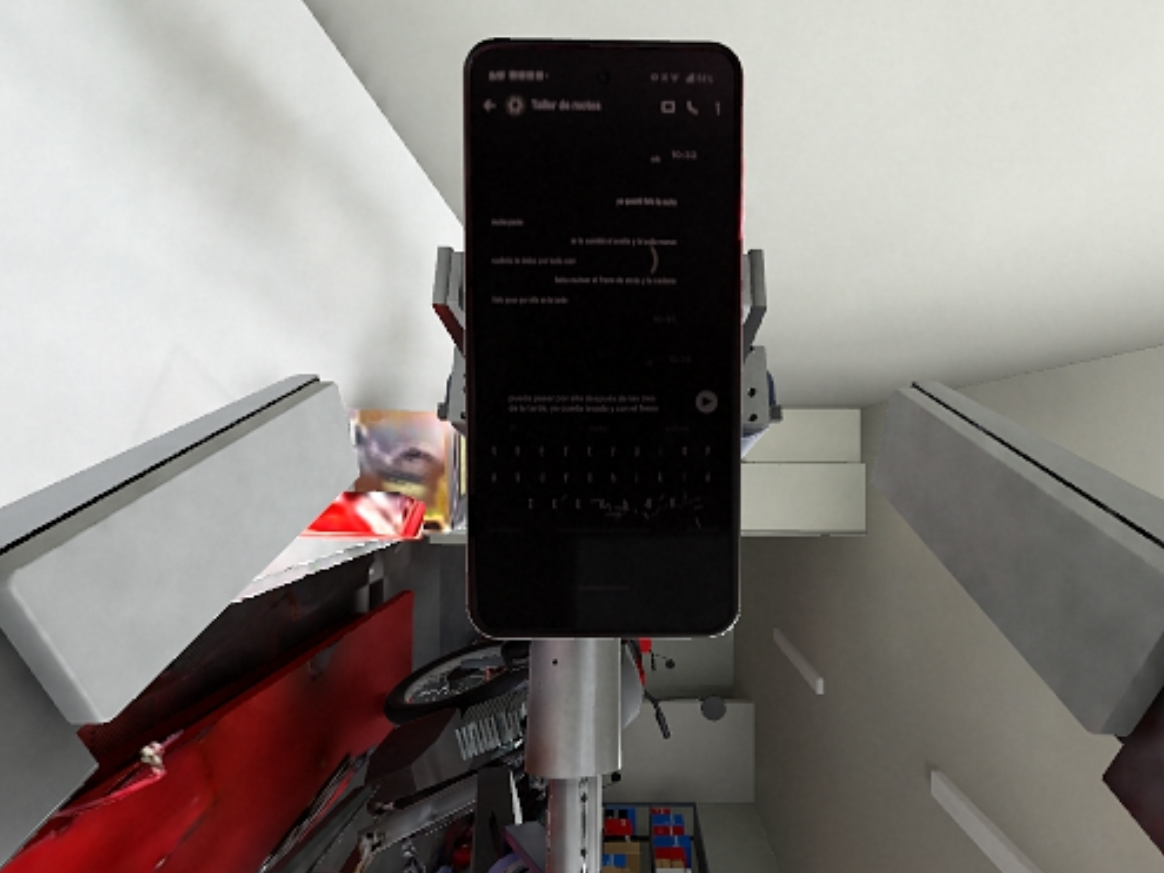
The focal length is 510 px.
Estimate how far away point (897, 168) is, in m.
0.588
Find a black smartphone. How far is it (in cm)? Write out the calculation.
Pixel: (610, 457)
Opposite edges: (604, 40), (604, 637)
Size in pixels = 637 - 40 = 597 px
Actual size: about 16.7 cm
Distance from the camera = focal length * actual size / size in pixels = 510 * 16.7 / 597 = 14.3 cm
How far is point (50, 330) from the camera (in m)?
0.199
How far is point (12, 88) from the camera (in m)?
0.187
